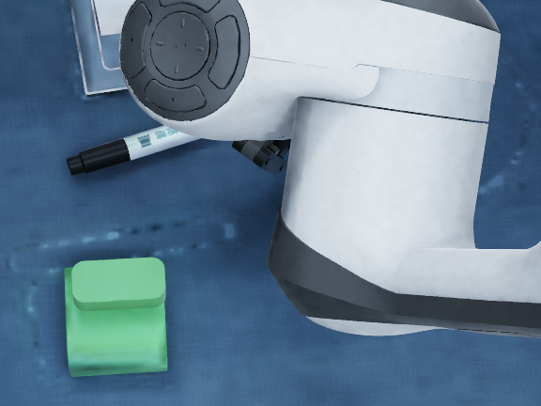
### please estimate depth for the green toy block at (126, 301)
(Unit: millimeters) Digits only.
865

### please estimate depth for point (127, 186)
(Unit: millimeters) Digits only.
955

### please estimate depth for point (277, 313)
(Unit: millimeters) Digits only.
926

